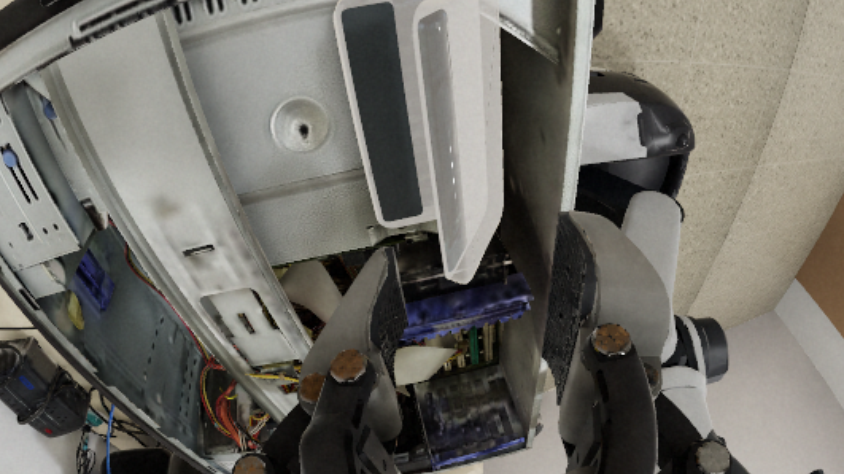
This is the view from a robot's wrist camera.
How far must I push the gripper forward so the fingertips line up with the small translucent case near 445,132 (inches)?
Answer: Roughly 1.4 inches ahead of the tips.
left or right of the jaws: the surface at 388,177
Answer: Left, judging by the image.
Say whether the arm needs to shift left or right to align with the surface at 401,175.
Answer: For the surface at 401,175, it's left.
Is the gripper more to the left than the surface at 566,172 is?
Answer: Yes
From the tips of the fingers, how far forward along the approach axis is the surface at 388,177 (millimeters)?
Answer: 85 millimeters along the approach axis.
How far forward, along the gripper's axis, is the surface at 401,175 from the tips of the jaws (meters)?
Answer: About 0.087 meters, forward only.
